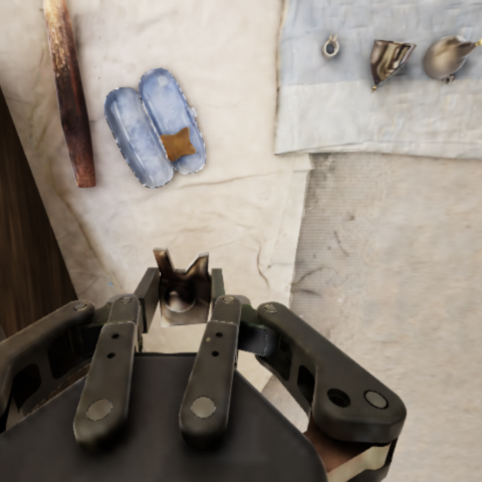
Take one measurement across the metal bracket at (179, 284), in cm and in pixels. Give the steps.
Physical size: about 3.2 cm
Opposite edges: (158, 287), (210, 282)
Size in pixels = sqrt((210 - 158)^2 + (287 - 282)^2) = 52 px
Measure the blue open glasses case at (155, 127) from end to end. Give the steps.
Physical size: about 13.1 cm
Opposite edges: (118, 145), (195, 110)
Size in pixels = sqrt((195 - 118)^2 + (145 - 110)^2) = 85 px
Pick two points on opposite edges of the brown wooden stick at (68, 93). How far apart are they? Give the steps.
Physical size: about 3.7 cm
Opposite edges: (57, 95), (83, 91)
Size in pixels = sqrt((83 - 57)^2 + (95 - 91)^2) = 26 px
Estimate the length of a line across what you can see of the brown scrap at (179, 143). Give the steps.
Physical size: about 4.1 cm
Opposite edges: (165, 148), (189, 140)
Size in pixels = sqrt((189 - 165)^2 + (148 - 140)^2) = 25 px
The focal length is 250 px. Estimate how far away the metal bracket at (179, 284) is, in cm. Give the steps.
Depth = focal length * physical size / size in pixels = 250 * 3.2 / 52 = 15.4 cm
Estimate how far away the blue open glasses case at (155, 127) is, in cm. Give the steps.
Depth = focal length * physical size / size in pixels = 250 * 13.1 / 85 = 38.5 cm
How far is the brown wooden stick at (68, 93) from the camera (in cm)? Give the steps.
Depth = focal length * physical size / size in pixels = 250 * 3.7 / 26 = 35.6 cm
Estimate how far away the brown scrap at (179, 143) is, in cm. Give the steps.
Depth = focal length * physical size / size in pixels = 250 * 4.1 / 25 = 41.0 cm
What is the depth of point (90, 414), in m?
0.061
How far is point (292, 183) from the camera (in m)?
0.426
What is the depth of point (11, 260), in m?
0.365
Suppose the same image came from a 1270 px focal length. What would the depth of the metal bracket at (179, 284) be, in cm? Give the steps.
Depth = focal length * physical size / size in pixels = 1270 * 3.2 / 52 = 78.2 cm
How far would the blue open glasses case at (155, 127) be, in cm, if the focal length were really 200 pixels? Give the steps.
Depth = focal length * physical size / size in pixels = 200 * 13.1 / 85 = 30.8 cm
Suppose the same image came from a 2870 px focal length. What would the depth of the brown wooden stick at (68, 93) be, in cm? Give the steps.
Depth = focal length * physical size / size in pixels = 2870 * 3.7 / 26 = 408.4 cm
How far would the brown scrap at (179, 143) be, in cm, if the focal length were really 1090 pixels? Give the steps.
Depth = focal length * physical size / size in pixels = 1090 * 4.1 / 25 = 178.8 cm
